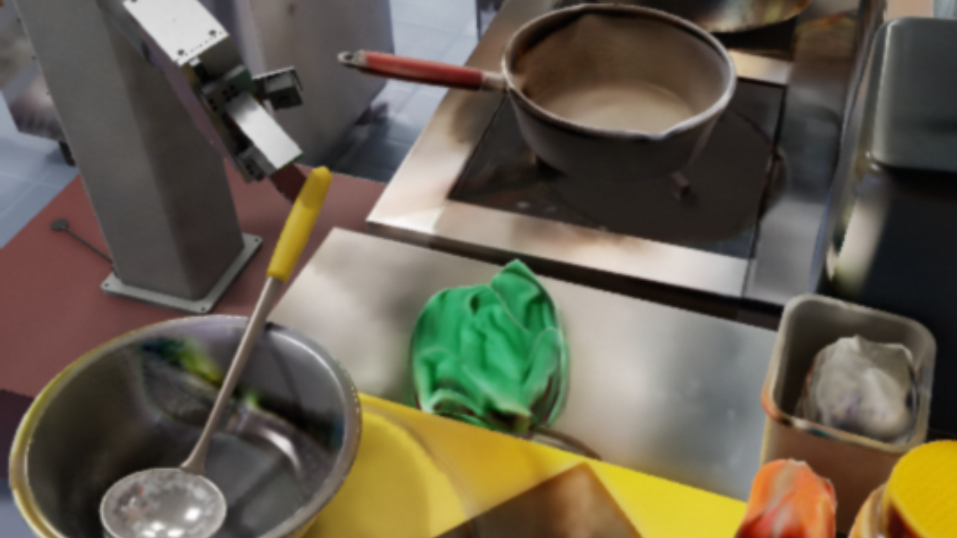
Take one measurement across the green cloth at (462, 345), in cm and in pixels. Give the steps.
Physical size ≈ 12.2 cm
Edges: (409, 345), (560, 345)
Size in the image = 560 - 409 = 151 px
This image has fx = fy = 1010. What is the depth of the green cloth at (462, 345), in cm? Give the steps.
Depth = focal length · physical size / size in the image = 1010 · 12.2 / 151 = 81.6 cm
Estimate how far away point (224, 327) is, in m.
0.71
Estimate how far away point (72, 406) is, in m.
0.67
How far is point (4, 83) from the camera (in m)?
2.05
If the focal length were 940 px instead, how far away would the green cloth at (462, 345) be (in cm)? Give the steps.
Depth = focal length · physical size / size in the image = 940 · 12.2 / 151 = 75.9 cm
